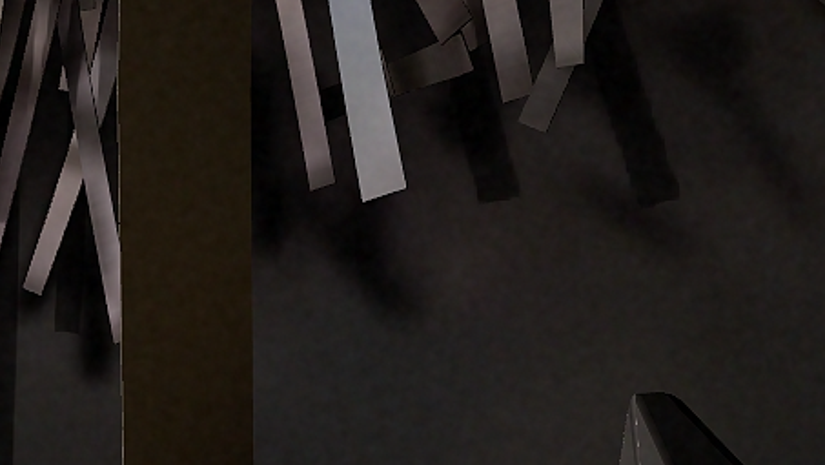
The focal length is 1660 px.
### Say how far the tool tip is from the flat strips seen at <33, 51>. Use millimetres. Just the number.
411

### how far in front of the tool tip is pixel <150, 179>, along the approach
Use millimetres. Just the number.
29

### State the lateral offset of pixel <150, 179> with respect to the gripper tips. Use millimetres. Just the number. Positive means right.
-10

